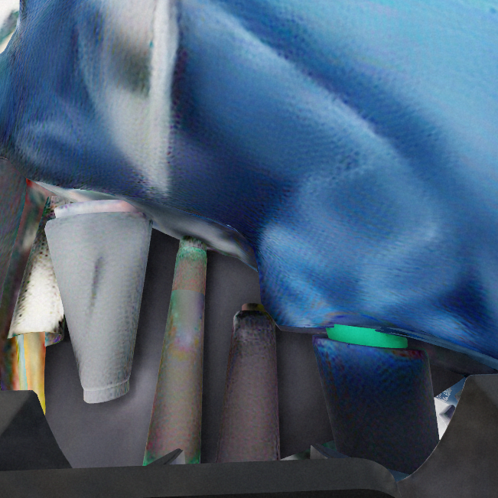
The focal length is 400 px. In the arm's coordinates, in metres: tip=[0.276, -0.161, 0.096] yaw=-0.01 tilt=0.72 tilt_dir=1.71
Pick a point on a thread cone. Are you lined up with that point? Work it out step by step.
Thread cone: pixel (163, 437)
Where the gripper would land if it went straight down: (262, 433)
Offset right in the image ≈ -0.050 m
Offset up in the image ≈ 0.000 m
Image right, in the arm's axes = (cos(yaw), sin(yaw)) = (cos(-0.01), sin(-0.01)) = (1.000, -0.010)
Image up, in the arm's axes = (-sin(yaw), cos(yaw)) = (0.010, 1.000)
Move = offset right * image right + offset up * image up = -0.050 * (1.000, -0.010) + 0.000 * (0.010, 1.000) = (-0.050, 0.001) m
Target = tip + move = (0.276, -0.161) + (-0.050, 0.001) = (0.226, -0.160) m
Length of the move = sqrt((-0.050)^2 + 0.001^2) = 0.050 m
Lined up (within 0.02 m)? 0.050 >= 0.02, so no
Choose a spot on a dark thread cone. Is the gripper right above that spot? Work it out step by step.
Dark thread cone: pixel (250, 337)
Where the gripper would land if it went straight down: (262, 433)
Offset right in the image ≈ -0.004 m
Offset up in the image ≈ 0.046 m
Image right, in the arm's axes = (cos(yaw), sin(yaw)) = (cos(-0.01), sin(-0.01)) = (1.000, -0.010)
Image up, in the arm's axes = (-sin(yaw), cos(yaw)) = (0.010, 1.000)
Move = offset right * image right + offset up * image up = -0.004 * (1.000, -0.010) + 0.046 * (0.010, 1.000) = (-0.004, 0.046) m
Target = tip + move = (0.276, -0.161) + (-0.004, 0.046) = (0.272, -0.115) m
Length of the move = sqrt((-0.004)^2 + 0.046^2) = 0.046 m
Lined up (within 0.02 m)? 0.046 >= 0.02, so no
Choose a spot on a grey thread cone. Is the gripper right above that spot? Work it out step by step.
Grey thread cone: pixel (86, 238)
Where the gripper would land if it went straight down: (262, 433)
Offset right in the image ≈ -0.090 m
Offset up in the image ≈ 0.099 m
Image right, in the arm's axes = (cos(yaw), sin(yaw)) = (cos(-0.01), sin(-0.01)) = (1.000, -0.010)
Image up, in the arm's axes = (-sin(yaw), cos(yaw)) = (0.010, 1.000)
Move = offset right * image right + offset up * image up = -0.090 * (1.000, -0.010) + 0.099 * (0.010, 1.000) = (-0.089, 0.100) m
Target = tip + move = (0.276, -0.161) + (-0.089, 0.100) = (0.187, -0.061) m
Length of the move = sqrt((-0.089)^2 + 0.100^2) = 0.134 m
Lined up (within 0.02 m)? 0.134 >= 0.02, so no
